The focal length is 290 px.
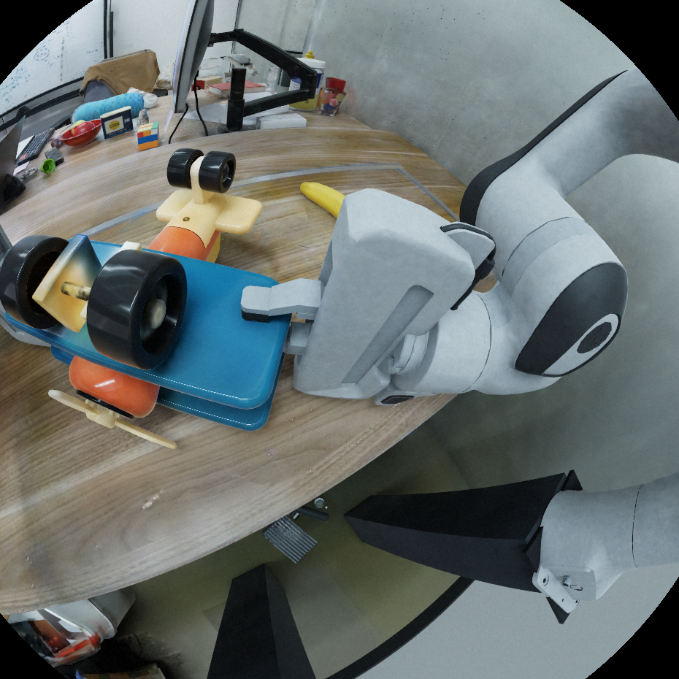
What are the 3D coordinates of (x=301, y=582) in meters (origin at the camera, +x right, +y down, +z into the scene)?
(-0.131, 0.899, 0.800)

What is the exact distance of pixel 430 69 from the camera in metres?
0.58

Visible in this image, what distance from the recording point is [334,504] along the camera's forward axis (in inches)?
38.97

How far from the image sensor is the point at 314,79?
0.58m

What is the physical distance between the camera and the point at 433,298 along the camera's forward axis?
15.0cm

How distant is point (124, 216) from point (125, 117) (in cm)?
58.1

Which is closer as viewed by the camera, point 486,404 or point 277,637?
point 277,637

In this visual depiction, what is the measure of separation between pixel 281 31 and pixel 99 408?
74.79 inches

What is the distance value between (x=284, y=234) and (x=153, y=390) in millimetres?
290

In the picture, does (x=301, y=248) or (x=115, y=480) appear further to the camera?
(x=301, y=248)

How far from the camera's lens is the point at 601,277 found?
11.8 cm

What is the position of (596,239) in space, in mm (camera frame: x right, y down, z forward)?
(167, -66, 128)

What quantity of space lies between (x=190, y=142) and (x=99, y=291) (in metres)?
0.62

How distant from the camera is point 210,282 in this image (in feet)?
0.61

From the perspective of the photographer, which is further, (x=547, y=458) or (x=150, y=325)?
(x=547, y=458)

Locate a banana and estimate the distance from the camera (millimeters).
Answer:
[312,190], 429 millimeters

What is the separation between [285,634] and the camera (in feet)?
1.19

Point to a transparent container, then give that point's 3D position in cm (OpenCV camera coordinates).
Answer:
[327, 104], at (-3.3, -86.6, 82.1)

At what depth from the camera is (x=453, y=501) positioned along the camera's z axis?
1.754 ft
